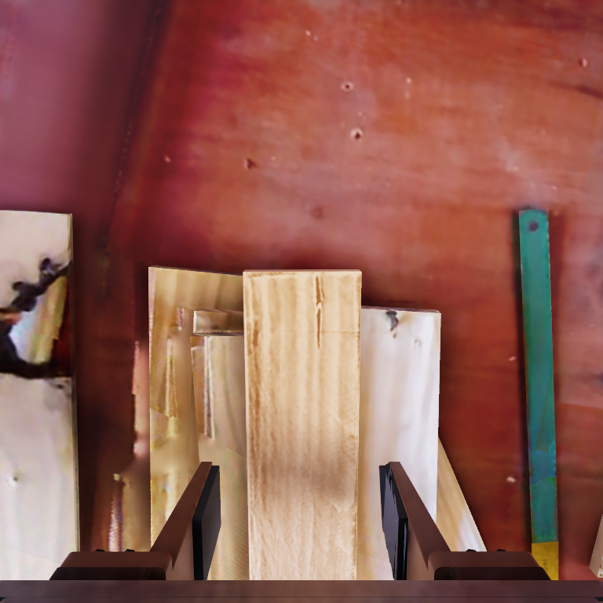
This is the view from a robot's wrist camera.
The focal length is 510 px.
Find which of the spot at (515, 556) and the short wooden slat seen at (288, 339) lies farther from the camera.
The short wooden slat seen at (288, 339).

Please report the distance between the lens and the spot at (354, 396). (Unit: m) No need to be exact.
0.20 m.

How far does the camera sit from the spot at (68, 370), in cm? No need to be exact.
22 cm.

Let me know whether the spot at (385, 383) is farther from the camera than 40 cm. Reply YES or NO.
NO.

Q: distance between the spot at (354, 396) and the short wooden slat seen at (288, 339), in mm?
35 mm.

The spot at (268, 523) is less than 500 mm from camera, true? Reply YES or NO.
YES.

